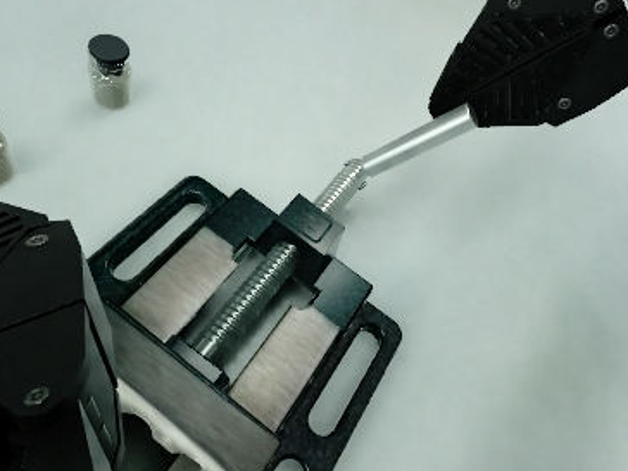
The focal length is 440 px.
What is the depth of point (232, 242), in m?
0.197
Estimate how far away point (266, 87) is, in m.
0.284
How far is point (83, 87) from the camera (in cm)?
24.2
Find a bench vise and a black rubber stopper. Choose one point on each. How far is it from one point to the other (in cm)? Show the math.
Bench vise: at (187, 404), depth ≈ 13.9 cm
Black rubber stopper: at (100, 50), depth ≈ 21.3 cm
Difference in the image plane ≈ 15.8 cm
Depth difference = 21.3 − 13.9 = 7.4 cm
Distance = √(difference in the image plane² + depth difference²) = √(15.8² + 7.4²) = 17.4 cm
